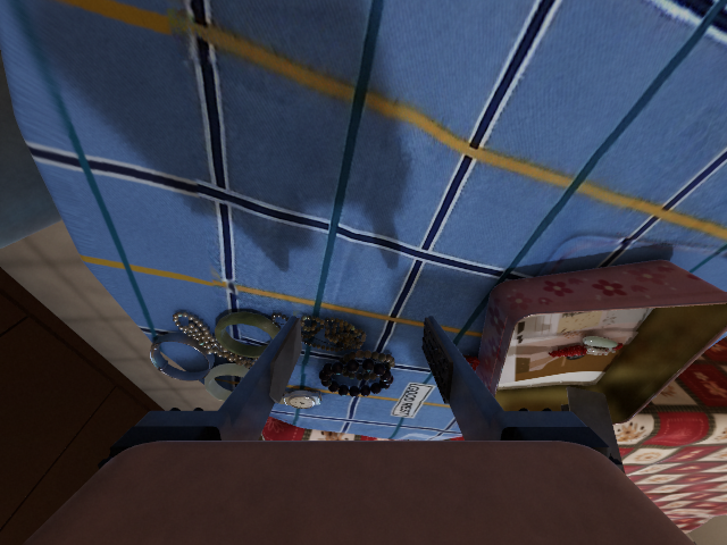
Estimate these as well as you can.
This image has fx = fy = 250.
In camera coordinates, the pink metal tin box at pixel (693, 299) has a depth of 6.9 inches.
Of the dark purple bead bracelet at pixel (353, 390) and the green jade bangle at pixel (220, 326), the one farther from the camera is the dark purple bead bracelet.
In this photo, of the silver metal bangle at pixel (182, 376) and the spot at (465, 210), the one closer to the camera is the spot at (465, 210).
From the camera, the spot at (131, 329) is more distant than the spot at (504, 371) by 33.6 inches.
The z-distance from the camera to the spot at (241, 352) is 10.5 inches.
Of the spot at (122, 229) and the jade pendant at pixel (577, 351), the more remote from the camera is the jade pendant at pixel (577, 351).
